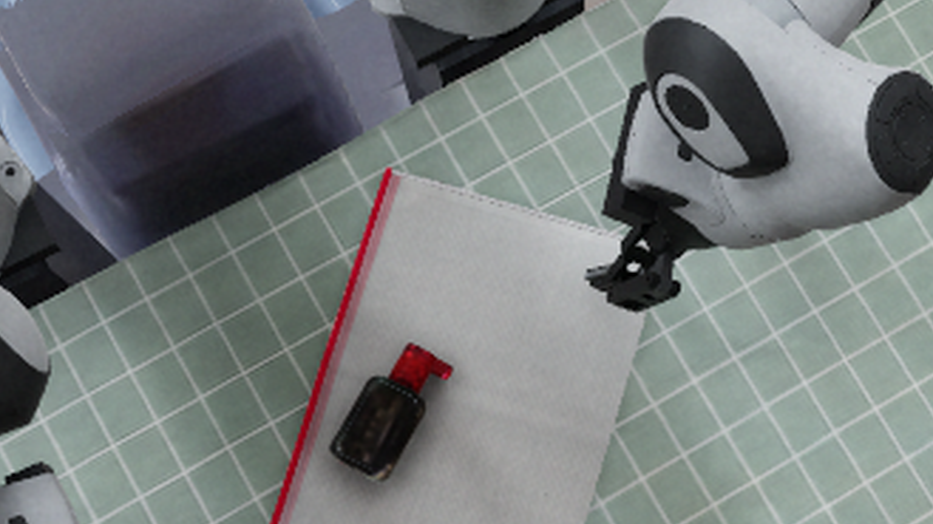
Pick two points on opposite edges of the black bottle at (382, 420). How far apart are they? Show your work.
Actual size ≈ 7.7 cm
Edge pixels: (354, 470), (403, 385)
Apparent size = √((403 - 354)² + (470 - 385)²) = 98 px
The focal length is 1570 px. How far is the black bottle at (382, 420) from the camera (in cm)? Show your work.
Depth = focal length × actual size / apparent size = 1570 × 7.7 / 98 = 123.4 cm
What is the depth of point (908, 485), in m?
1.254
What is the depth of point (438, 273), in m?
1.285
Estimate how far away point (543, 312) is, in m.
1.278
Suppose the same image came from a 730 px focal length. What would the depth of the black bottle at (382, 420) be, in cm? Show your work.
Depth = focal length × actual size / apparent size = 730 × 7.7 / 98 = 57.4 cm
